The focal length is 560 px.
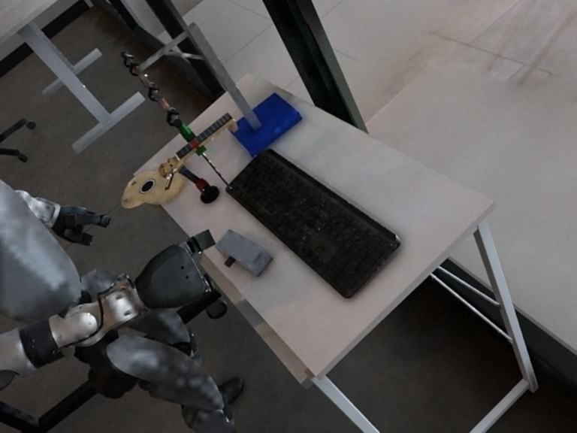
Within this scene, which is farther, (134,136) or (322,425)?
(134,136)

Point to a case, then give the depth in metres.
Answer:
(252,252), 0.990 metres

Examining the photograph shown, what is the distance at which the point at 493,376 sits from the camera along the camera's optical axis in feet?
4.743

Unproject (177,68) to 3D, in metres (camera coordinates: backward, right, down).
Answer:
(-3.043, -0.605, -0.810)

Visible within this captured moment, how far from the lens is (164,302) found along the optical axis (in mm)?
777

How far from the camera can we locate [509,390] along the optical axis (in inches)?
55.43

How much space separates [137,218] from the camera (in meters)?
2.568

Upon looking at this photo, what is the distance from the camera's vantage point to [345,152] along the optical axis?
3.603ft

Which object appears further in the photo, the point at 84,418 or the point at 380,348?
the point at 84,418

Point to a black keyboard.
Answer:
[321, 230]

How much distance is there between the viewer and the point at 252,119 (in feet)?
3.989

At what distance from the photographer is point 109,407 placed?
1949mm

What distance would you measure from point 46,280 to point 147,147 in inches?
79.85

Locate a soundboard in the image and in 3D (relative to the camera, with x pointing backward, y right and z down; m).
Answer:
(155, 186), at (-1.311, -0.314, -0.070)

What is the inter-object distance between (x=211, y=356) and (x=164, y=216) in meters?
0.790

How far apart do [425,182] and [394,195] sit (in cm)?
5.8

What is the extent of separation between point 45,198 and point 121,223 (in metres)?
0.739

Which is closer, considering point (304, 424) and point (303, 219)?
point (303, 219)

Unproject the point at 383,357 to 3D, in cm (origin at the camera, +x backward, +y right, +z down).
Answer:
(-161.3, 27.5, 40.8)

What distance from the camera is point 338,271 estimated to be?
0.913 meters
